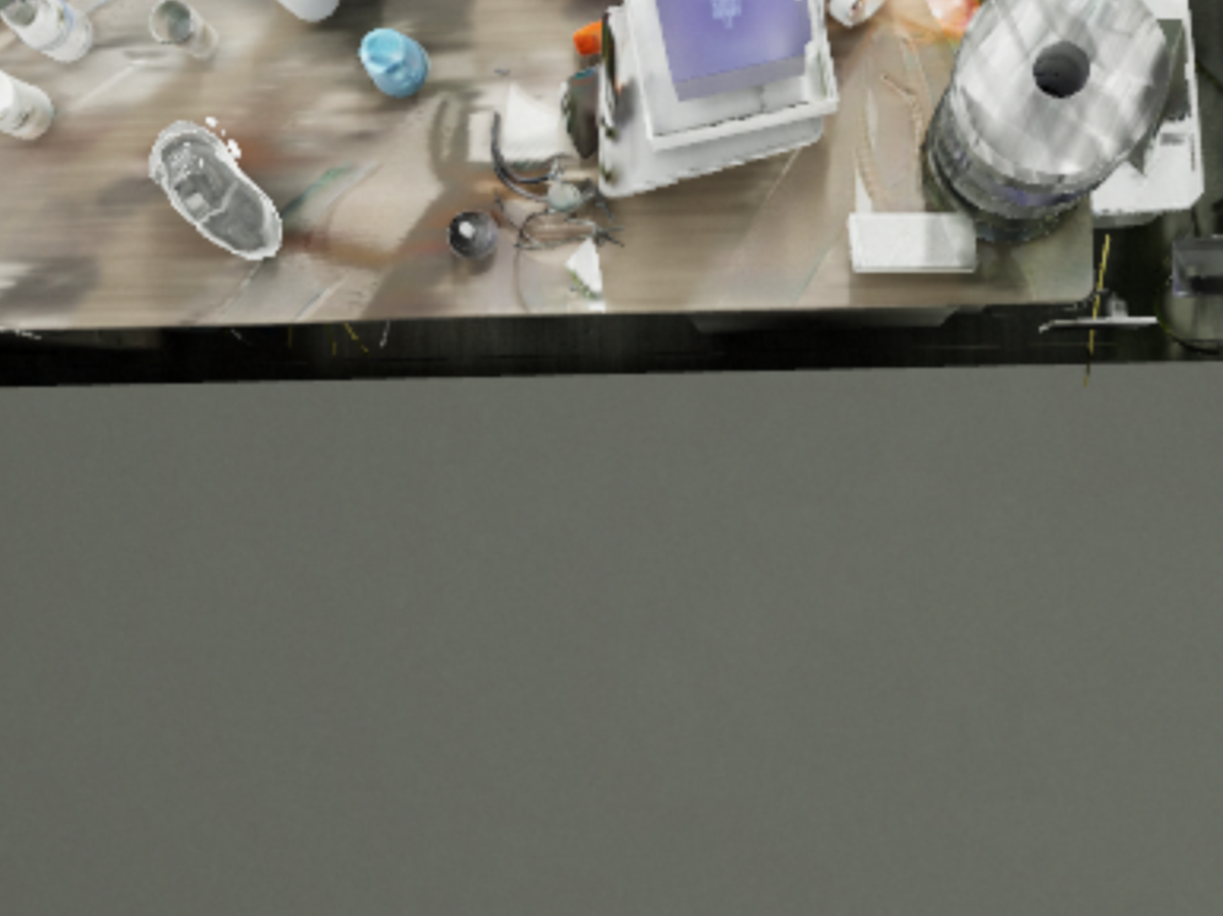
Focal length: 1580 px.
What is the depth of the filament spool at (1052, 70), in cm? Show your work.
True size ≈ 19.9 cm
Opposite edges: (985, 3), (1130, 148)
Size in the image = √((1130 - 985)² + (148 - 3)²) = 205 px
Depth = focal length · true size / size in the image = 1580 · 19.9 / 205 = 153.4 cm
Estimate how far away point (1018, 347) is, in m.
2.67
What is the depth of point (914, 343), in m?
2.70
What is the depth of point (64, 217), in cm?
209.0
